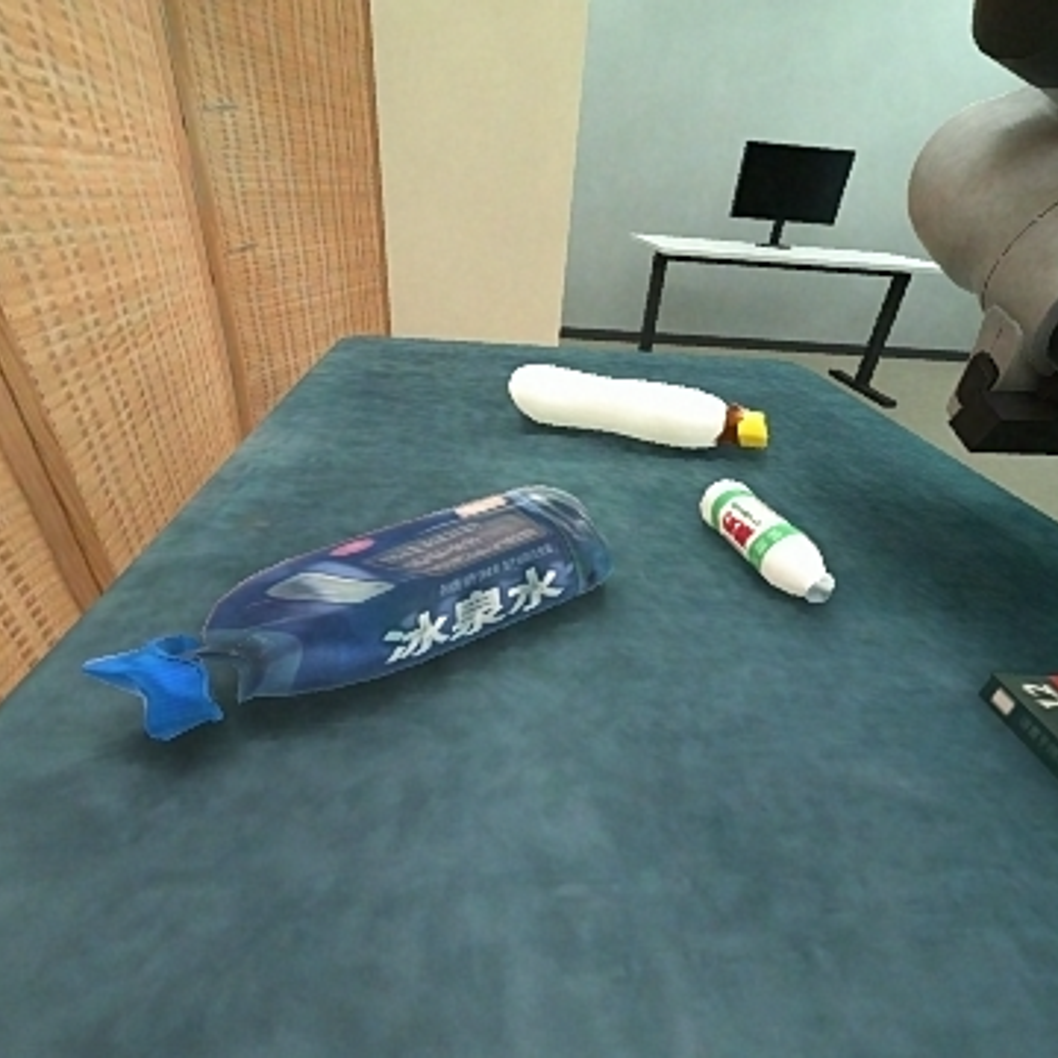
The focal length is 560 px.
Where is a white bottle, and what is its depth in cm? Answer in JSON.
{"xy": [697, 415], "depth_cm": 52.6}
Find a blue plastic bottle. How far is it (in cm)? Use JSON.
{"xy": [301, 636], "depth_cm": 24.1}
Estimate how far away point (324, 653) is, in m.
0.243
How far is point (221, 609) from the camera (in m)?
0.242
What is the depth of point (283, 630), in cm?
23.9
